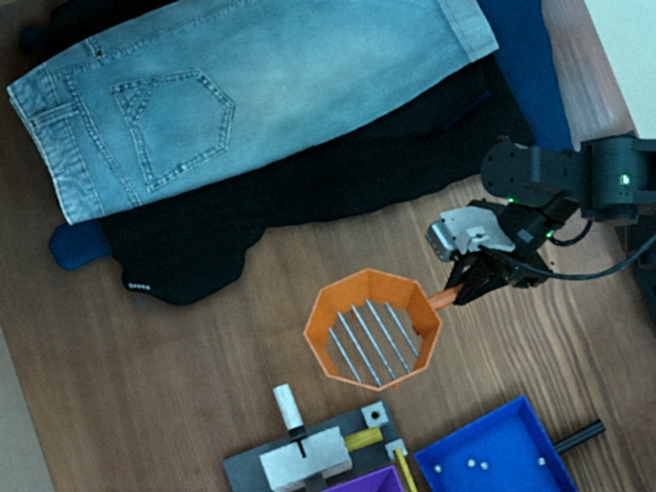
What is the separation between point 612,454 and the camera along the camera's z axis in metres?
2.127

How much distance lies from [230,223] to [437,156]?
0.265 m

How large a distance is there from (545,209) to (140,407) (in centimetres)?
59.5

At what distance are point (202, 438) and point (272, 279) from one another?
0.209m

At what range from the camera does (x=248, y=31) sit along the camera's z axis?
214.2 cm

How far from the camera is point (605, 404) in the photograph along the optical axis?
213.7cm

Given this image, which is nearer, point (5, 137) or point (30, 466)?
point (30, 466)

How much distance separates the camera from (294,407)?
196.1 centimetres

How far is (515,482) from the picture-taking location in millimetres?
2120

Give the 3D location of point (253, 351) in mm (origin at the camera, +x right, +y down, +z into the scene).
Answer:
(-90, 127, 2160)

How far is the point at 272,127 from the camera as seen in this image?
213.7 cm

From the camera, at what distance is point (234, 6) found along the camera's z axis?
214.7 centimetres

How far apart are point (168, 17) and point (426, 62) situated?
31.5cm

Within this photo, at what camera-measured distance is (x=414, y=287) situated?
1934 mm

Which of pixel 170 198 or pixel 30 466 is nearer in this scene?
pixel 30 466

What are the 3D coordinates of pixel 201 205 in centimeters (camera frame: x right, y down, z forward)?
(-15.3, -4.9, 216.4)
